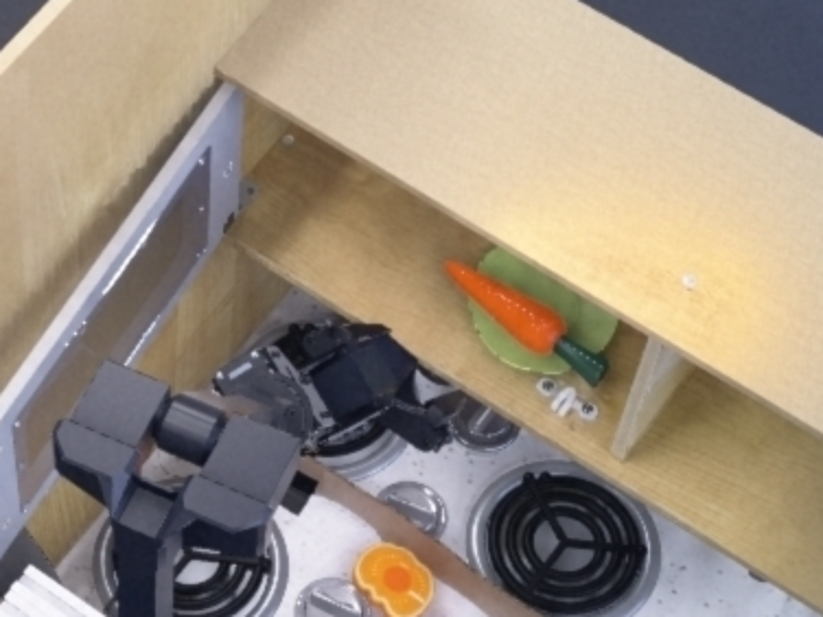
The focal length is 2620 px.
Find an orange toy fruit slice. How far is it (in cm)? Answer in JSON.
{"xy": [392, 589], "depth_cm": 183.1}
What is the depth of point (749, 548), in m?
1.595
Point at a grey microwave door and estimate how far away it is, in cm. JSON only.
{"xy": [66, 359], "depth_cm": 152.1}
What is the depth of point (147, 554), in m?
1.202
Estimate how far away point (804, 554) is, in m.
1.592
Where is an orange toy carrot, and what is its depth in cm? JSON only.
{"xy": [491, 294], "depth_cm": 165.8}
